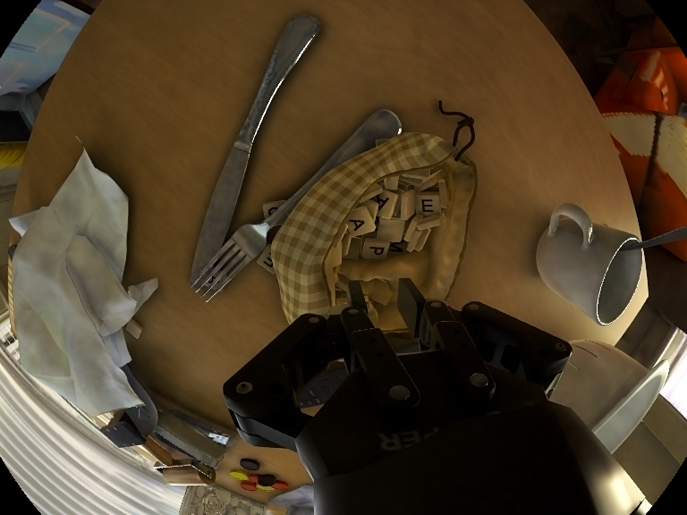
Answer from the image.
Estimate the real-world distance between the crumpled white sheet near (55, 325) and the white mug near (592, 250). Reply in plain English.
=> The straight-line distance between the crumpled white sheet near (55, 325) and the white mug near (592, 250) is 477 millimetres.
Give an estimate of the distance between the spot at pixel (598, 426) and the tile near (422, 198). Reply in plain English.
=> The direct distance between the spot at pixel (598, 426) and the tile near (422, 198) works out to 229 millimetres.
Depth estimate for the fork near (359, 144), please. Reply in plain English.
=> The camera sees the fork near (359, 144) at a depth of 193 millimetres.
